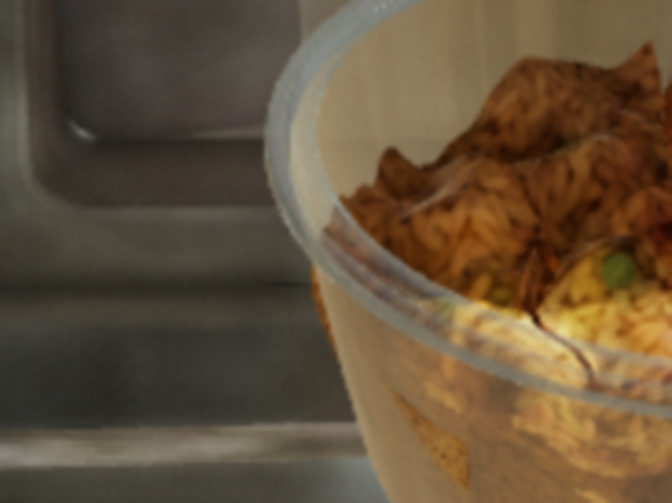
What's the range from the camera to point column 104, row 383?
About 52.2 centimetres
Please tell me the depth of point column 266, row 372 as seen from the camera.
About 52.6 centimetres
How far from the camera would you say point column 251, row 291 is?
About 54.8 centimetres
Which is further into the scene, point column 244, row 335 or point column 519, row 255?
Point column 244, row 335
